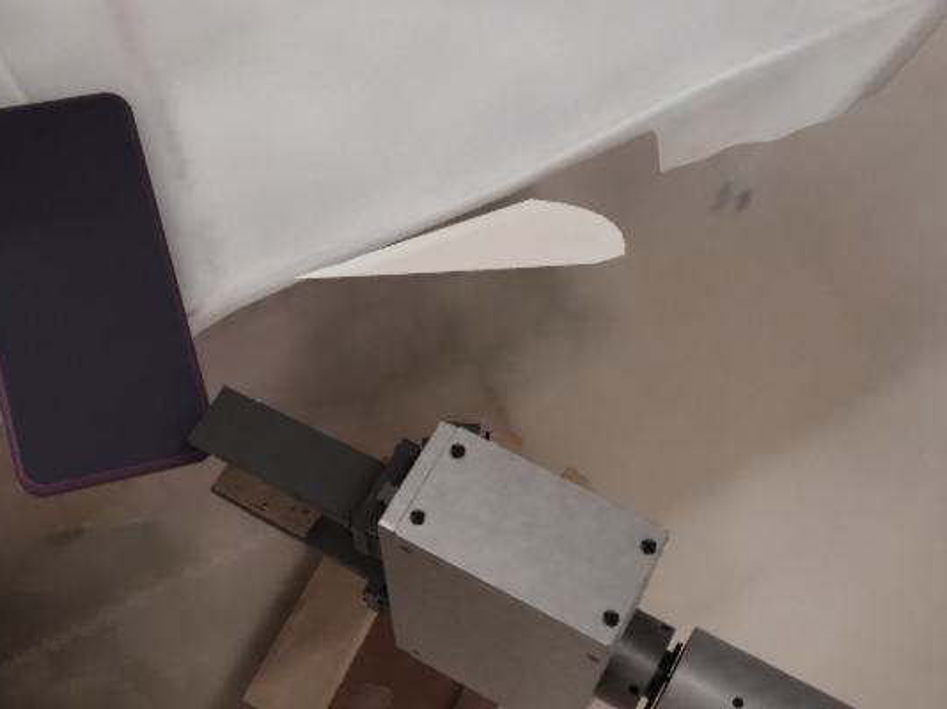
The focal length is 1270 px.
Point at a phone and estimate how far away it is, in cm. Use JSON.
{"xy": [71, 217], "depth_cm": 52.1}
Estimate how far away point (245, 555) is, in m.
1.01
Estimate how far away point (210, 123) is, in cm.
55.7
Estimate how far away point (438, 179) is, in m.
0.57
